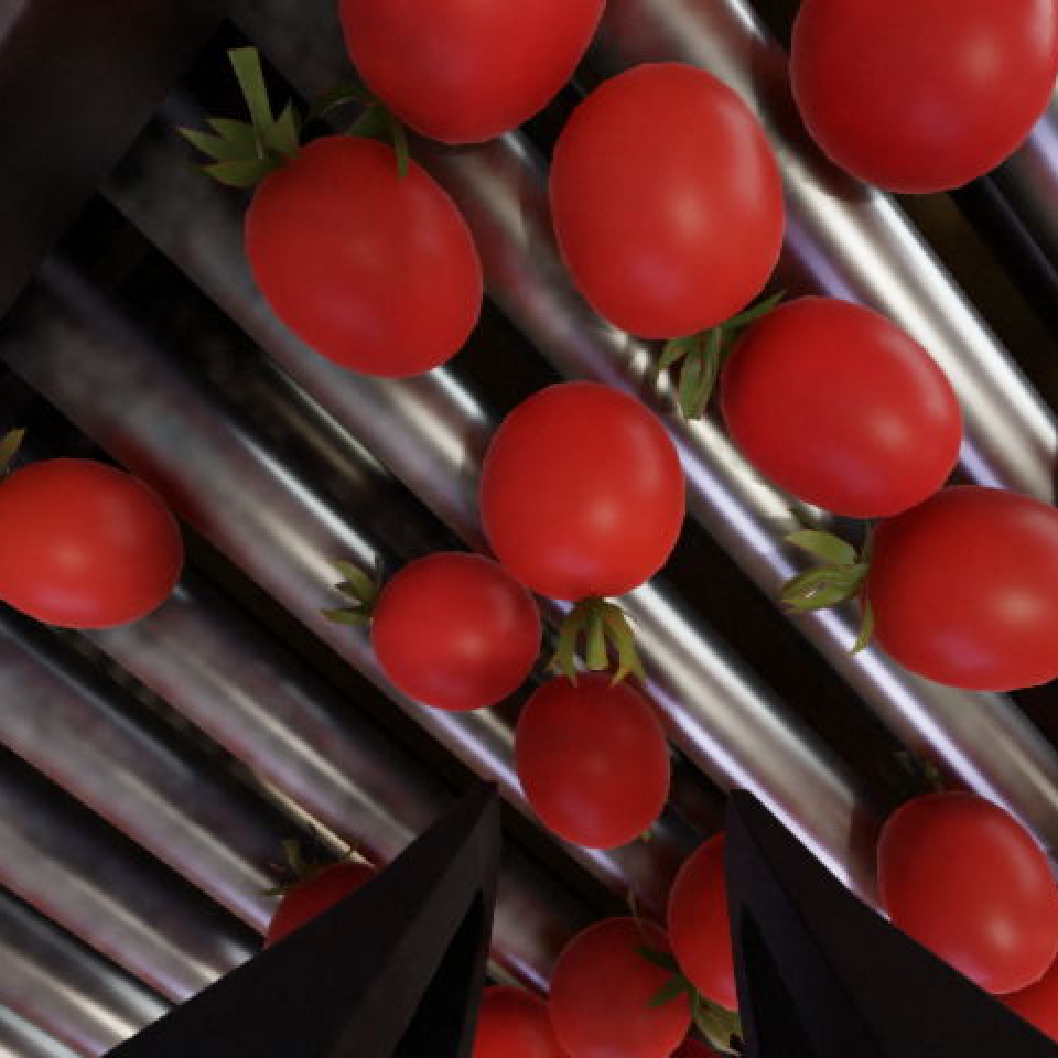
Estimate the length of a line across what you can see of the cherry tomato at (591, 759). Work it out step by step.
Actual span ≈ 2.7 cm
Opposite edges: (518, 718), (667, 802)
Span in pixels = √((667 - 518)² + (802 - 718)²) = 171 px
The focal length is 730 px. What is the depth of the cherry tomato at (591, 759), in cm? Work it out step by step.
Depth = focal length · actual span / span in pixels = 730 · 2.7 / 171 = 11.5 cm
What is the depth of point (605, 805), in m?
0.106
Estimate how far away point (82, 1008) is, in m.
0.162
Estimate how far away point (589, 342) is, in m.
0.103
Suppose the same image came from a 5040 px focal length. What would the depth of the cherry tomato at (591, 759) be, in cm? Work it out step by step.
Depth = focal length · actual span / span in pixels = 5040 · 2.7 / 171 = 79.6 cm
